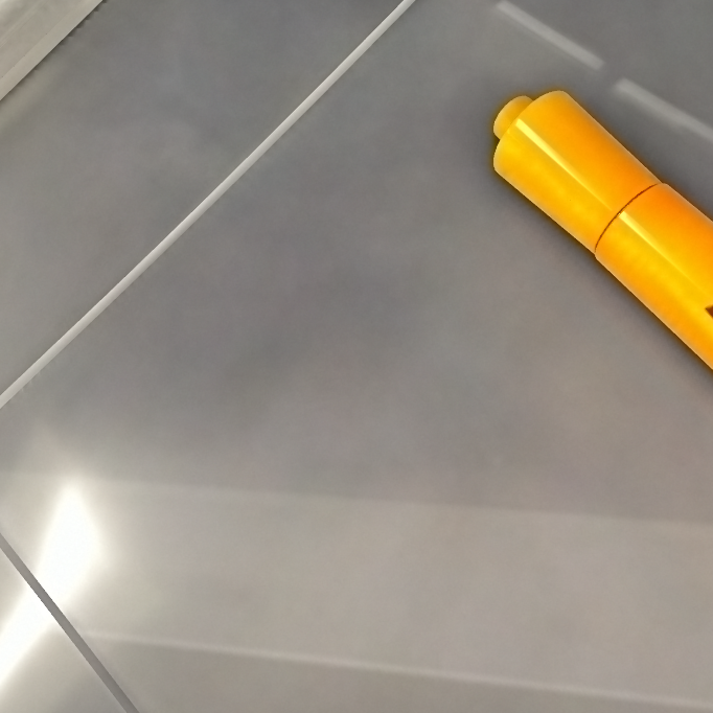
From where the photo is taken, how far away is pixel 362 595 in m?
0.138

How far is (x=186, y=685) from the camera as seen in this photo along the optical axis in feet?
0.457

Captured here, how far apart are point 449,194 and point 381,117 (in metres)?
0.023

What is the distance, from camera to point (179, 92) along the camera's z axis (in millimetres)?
176

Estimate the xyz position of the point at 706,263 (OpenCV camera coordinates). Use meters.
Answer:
(0.053, -0.014, 0.123)

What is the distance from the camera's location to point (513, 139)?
0.139 m

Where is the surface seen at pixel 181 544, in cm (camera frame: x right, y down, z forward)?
(-3.0, 3.2, 14.7)

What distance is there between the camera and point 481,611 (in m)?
0.133

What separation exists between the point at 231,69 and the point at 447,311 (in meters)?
0.073

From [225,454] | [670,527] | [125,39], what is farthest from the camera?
[125,39]

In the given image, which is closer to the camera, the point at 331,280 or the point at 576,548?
the point at 576,548

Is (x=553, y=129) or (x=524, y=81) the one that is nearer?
(x=553, y=129)

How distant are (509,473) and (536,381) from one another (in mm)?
17

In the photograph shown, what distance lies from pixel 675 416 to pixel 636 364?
11mm

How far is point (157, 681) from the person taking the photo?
140 millimetres

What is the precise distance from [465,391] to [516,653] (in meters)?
0.043

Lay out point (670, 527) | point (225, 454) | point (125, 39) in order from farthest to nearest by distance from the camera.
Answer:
point (125, 39) > point (225, 454) > point (670, 527)

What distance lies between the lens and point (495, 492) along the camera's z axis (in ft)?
0.453

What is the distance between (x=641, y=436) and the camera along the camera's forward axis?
13.5 centimetres

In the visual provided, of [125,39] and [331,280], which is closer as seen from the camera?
[331,280]

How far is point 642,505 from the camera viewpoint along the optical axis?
0.433ft

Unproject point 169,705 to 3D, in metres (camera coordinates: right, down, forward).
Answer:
(-0.030, 0.057, 0.139)

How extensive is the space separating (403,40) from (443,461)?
8.8 centimetres
